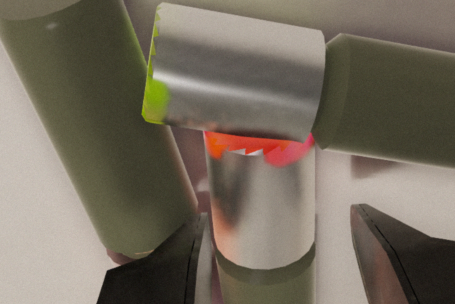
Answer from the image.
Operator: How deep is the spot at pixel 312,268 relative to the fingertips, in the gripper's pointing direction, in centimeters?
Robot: 0.5
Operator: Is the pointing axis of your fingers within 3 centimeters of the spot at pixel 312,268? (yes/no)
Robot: Yes
